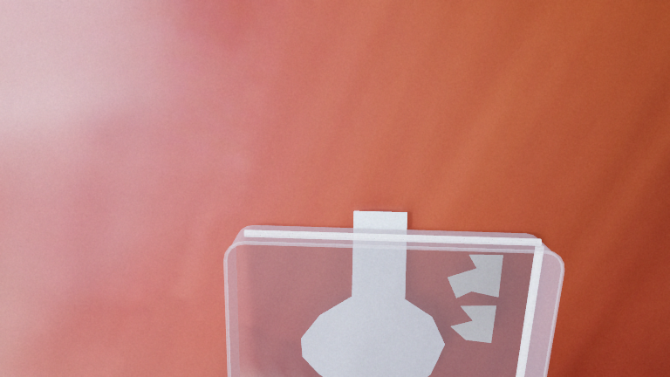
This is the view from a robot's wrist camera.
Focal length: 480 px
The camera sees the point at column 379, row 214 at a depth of 107 millimeters.
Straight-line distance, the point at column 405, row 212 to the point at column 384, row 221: 5 millimeters.
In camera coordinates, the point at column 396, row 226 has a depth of 107 millimeters.
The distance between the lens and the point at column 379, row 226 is 107 millimeters.
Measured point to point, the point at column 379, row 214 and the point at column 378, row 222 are 2 millimeters apart.
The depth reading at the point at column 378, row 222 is 107 millimeters.
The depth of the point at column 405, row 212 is 106 millimeters.
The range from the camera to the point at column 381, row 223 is 107 millimeters.
